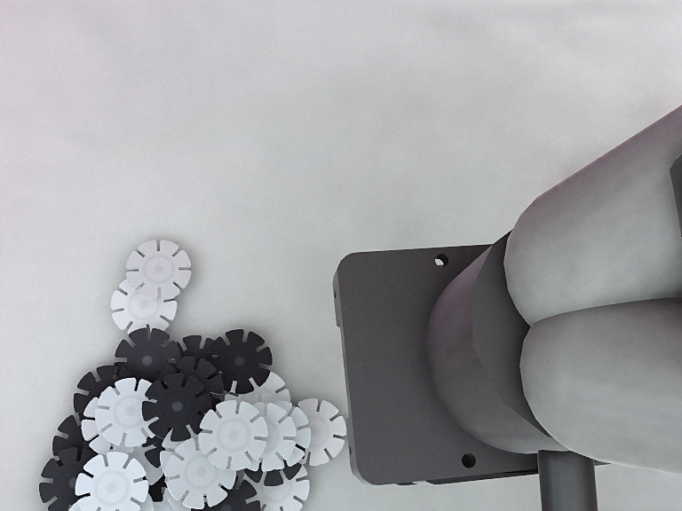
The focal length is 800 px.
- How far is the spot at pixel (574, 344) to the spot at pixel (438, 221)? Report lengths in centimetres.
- Approximately 27.1 centimeters.
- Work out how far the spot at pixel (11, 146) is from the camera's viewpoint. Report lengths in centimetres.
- About 41.0 centimeters from the camera.
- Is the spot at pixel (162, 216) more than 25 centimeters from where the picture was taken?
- Yes.
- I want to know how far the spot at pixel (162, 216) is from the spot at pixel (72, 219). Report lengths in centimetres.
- That's roughly 4.4 centimeters.
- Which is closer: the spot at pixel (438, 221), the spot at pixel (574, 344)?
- The spot at pixel (574, 344) sits closer.
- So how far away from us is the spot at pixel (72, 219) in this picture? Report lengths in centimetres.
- Maybe 40.4 centimeters.
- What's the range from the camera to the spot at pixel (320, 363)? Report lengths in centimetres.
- The camera is 40.3 centimeters from the spot at pixel (320, 363).
